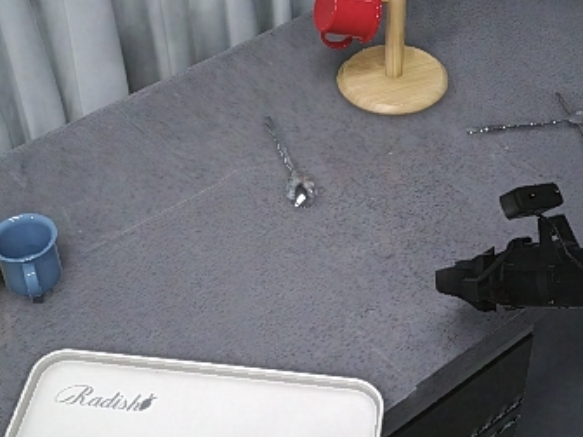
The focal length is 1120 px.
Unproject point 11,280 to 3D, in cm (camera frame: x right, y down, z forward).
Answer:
(-31.4, 6.9, 126.1)

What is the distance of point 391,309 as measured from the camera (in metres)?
1.241

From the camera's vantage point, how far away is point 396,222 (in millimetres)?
1338

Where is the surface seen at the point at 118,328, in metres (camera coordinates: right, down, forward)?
(-0.190, 0.121, 1.237)

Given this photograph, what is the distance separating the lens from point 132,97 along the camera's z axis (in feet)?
5.020

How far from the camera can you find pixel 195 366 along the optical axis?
118.0 centimetres

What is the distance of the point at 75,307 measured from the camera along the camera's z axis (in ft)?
4.138

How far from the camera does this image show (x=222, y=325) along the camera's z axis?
4.051ft

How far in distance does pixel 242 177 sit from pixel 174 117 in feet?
0.515

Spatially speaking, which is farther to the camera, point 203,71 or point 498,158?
point 203,71

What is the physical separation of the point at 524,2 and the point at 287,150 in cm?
48.2

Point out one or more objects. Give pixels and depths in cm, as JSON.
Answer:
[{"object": "metal spoon", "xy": [302, 196], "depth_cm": 136.3}, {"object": "wooden mug tree", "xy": [370, 77], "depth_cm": 152.5}, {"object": "blue mug", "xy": [28, 247], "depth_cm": 130.7}, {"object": "red mug", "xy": [361, 13], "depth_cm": 141.2}]

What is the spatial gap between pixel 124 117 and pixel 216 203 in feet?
0.717

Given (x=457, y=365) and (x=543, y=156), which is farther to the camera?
(x=543, y=156)

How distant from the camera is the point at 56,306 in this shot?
126.4 cm

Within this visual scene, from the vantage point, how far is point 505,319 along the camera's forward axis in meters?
1.224

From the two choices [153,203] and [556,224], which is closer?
[556,224]

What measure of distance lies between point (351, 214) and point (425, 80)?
0.884 feet
